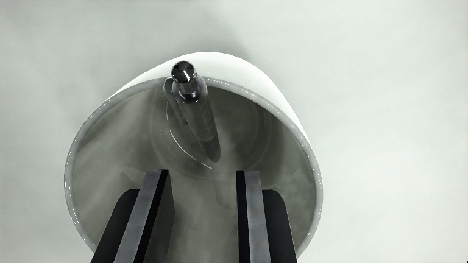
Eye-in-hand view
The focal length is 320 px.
- Is point (176, 220) right of the gripper or left of it?
= left
- Is point (75, 163) right of the gripper or left of it?
= left
- Is point (23, 233) right of the gripper or left of it?
= left
- What's the forward offset of point (23, 233) from the fingertips along the tool axis (cm)? Roughly is fine. Leave out the unit.
= 8
- What's the approach distance from the fingertips to point (176, 220) (cm)? Roughly is fine. Leave out the unit.
= 3
- Is point (75, 163) still farther away than 2 centimetres along the line the tool tip is pointing?
= no
